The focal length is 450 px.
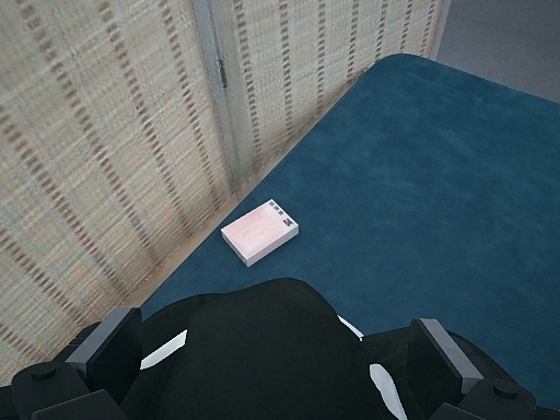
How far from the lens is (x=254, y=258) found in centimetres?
50.4

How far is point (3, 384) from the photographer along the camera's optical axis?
60.4 cm

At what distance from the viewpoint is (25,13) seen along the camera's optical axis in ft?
1.27

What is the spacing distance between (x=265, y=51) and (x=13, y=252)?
398 mm

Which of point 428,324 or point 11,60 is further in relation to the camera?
point 11,60

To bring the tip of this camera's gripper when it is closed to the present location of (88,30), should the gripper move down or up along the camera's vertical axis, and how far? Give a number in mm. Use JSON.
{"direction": "up", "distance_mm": 213}

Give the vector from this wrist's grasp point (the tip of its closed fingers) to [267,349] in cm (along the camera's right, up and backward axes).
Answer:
(-0.2, 0.2, 2.6)

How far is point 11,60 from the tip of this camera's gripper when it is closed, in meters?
0.38

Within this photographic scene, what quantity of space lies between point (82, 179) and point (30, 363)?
289 millimetres

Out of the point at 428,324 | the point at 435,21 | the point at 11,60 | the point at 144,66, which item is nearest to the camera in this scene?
the point at 428,324

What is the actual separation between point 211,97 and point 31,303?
34.7 centimetres

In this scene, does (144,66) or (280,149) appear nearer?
(144,66)

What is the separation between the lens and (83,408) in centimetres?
7.9

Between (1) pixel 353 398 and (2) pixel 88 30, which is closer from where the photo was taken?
(1) pixel 353 398

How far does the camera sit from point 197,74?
56.0 cm

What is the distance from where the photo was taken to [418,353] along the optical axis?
0.441 feet

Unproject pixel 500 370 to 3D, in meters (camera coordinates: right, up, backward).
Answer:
(0.112, -0.081, -0.229)

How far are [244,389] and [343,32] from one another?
664 mm

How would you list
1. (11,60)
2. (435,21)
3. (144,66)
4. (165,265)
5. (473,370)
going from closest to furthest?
(473,370) → (11,60) → (144,66) → (165,265) → (435,21)

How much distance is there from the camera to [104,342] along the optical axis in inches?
4.55

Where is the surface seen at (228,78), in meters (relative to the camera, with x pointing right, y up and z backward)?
(-0.069, 0.174, -0.597)

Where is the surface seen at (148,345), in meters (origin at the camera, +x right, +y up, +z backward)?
(-0.059, -0.061, -0.203)

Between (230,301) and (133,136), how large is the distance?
0.45 meters

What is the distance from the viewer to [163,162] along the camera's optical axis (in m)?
0.60

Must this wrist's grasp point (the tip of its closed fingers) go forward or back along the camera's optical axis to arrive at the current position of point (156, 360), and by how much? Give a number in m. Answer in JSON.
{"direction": "forward", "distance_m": 0.023}

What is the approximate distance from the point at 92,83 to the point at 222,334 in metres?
0.42

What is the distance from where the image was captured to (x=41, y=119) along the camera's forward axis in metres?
0.45
